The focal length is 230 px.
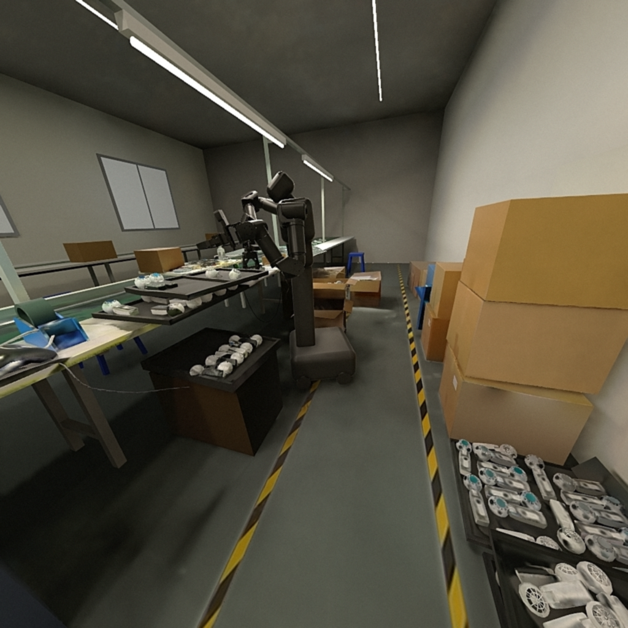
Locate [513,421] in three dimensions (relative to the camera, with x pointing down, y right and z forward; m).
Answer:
(0.485, 0.897, 1.015)

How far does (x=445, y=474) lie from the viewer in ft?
3.340

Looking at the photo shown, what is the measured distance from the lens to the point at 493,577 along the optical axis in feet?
2.308

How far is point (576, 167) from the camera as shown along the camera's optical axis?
46.76 inches

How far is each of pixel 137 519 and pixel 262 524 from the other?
0.509 meters

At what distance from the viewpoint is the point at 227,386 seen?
0.964 m

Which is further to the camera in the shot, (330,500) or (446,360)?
(446,360)

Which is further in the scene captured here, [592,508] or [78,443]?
[78,443]

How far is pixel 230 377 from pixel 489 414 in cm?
120.4

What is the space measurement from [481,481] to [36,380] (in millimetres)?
1616

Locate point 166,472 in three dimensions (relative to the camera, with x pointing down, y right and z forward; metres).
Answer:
(0.756, -0.704, 1.075)

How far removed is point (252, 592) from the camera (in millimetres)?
712

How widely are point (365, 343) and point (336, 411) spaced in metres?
0.891

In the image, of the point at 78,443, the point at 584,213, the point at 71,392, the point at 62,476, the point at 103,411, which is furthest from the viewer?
the point at 71,392

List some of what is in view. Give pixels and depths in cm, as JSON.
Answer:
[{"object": "cardboard box", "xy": [508, 334], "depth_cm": 94.2}, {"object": "low black tray", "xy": [202, 342], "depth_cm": 133.6}, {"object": "cardboard carton", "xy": [227, 416], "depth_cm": 107.5}]

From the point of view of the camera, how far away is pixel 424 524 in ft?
2.799

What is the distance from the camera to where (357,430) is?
4.097ft

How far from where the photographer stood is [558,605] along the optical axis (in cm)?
59.6
